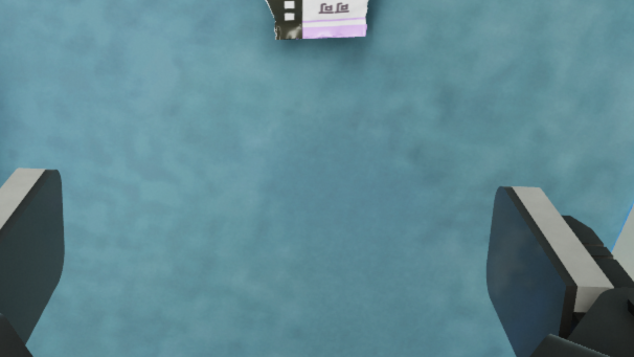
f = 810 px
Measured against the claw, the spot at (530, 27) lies right.
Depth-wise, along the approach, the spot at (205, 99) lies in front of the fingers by 246 millimeters.
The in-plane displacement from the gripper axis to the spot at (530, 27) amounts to 121 millimeters right and 19 millimeters down.
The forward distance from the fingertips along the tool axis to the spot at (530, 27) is 249 millimeters.
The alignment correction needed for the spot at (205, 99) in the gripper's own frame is 39 millimeters left and 55 millimeters down.
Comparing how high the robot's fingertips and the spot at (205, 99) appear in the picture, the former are lower.
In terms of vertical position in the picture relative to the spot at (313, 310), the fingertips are further up.
